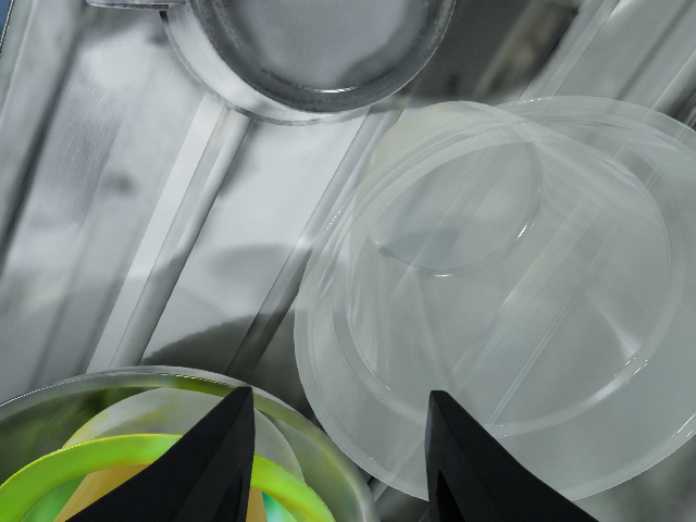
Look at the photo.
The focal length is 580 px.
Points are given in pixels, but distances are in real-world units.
Give me the direct distance from point [359, 146] to point [269, 107]. Answer in a sentence. Answer: From point [359, 146] to point [269, 107] it is 2.1 in.
Give me the direct distance from point [517, 72] to point [0, 162]. Answer in a sentence. Answer: From point [517, 72] to point [0, 162] it is 7.6 in.
Give me the direct distance from point [259, 219] to point [285, 25]. Answer in a sentence. Answer: From point [259, 219] to point [285, 25] it is 4.0 in.
